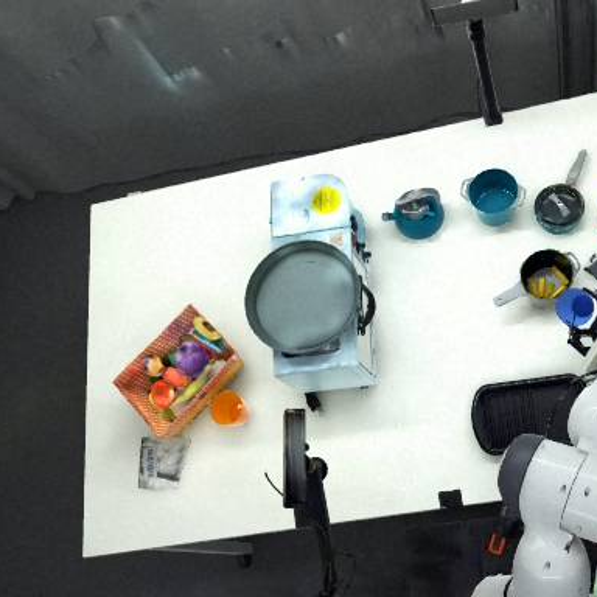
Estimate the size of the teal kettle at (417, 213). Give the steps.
Real size ≈ 13.8 cm
Edges: (399, 233), (439, 192)
Apparent size = sqrt((439 - 399)^2 + (233 - 192)^2) = 57 px
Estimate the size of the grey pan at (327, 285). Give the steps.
Real size ≈ 25.1 cm
Edges: (259, 339), (344, 254)
Apparent size = sqrt((344 - 259)^2 + (339 - 254)^2) = 120 px
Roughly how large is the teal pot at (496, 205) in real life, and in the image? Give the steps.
Real size ≈ 12.6 cm
Edges: (475, 177), (513, 216)
Apparent size = sqrt((513 - 475)^2 + (216 - 177)^2) = 54 px
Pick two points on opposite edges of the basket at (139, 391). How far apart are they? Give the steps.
Real size ≈ 26.0 cm
Edges: (140, 414), (219, 332)
Apparent size = sqrt((219 - 140)^2 + (414 - 332)^2) = 114 px
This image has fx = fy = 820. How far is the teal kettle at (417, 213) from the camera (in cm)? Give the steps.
Distance = focal length * real size / apparent size = 820 * 13.8 / 57 = 198.5 cm
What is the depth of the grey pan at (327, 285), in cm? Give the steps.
Distance = focal length * real size / apparent size = 820 * 25.1 / 120 = 171.5 cm
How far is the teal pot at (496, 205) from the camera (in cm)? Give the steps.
Distance = focal length * real size / apparent size = 820 * 12.6 / 54 = 191.3 cm
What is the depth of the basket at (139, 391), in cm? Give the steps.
Distance = focal length * real size / apparent size = 820 * 26.0 / 114 = 187.0 cm
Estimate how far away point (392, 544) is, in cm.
246.1
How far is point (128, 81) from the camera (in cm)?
248.0
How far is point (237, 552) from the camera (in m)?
2.395
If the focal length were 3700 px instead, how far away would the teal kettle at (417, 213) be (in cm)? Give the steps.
Distance = focal length * real size / apparent size = 3700 * 13.8 / 57 = 895.8 cm
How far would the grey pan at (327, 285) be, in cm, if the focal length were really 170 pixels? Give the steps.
Distance = focal length * real size / apparent size = 170 * 25.1 / 120 = 35.6 cm
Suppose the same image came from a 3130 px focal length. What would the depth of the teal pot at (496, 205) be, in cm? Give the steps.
Distance = focal length * real size / apparent size = 3130 * 12.6 / 54 = 730.3 cm
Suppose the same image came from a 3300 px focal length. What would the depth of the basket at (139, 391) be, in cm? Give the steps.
Distance = focal length * real size / apparent size = 3300 * 26.0 / 114 = 752.6 cm
